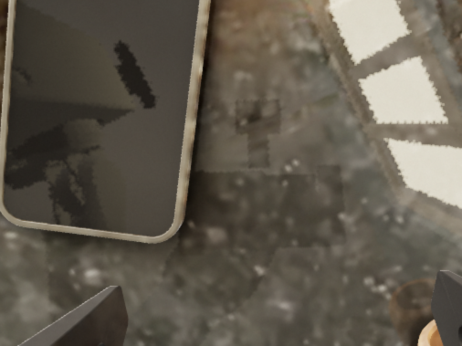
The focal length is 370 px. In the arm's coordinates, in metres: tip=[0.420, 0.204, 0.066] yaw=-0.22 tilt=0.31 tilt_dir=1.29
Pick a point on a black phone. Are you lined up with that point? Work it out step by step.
Black phone: pixel (132, 128)
Going straight down, the gripper lands at: (270, 230)
Gap right in the image: about -0.057 m
Gap up in the image: about 0.049 m
Image right, in the arm's axes = (cos(yaw), sin(yaw)) = (cos(-0.22), sin(-0.22)) = (0.976, -0.218)
Image up, in the arm's axes = (-sin(yaw), cos(yaw)) = (0.218, 0.976)
Move = gap right * image right + gap up * image up = -0.057 * (0.976, -0.218) + 0.049 * (0.218, 0.976) = (-0.045, 0.060) m
New position = tip + move = (0.420, 0.204) + (-0.045, 0.060) = (0.375, 0.264) m
Distance to move = sqrt((-0.045)^2 + 0.060^2) = 0.075 m
Lined up (within 0.02 m)? 0.075 >= 0.02, so no
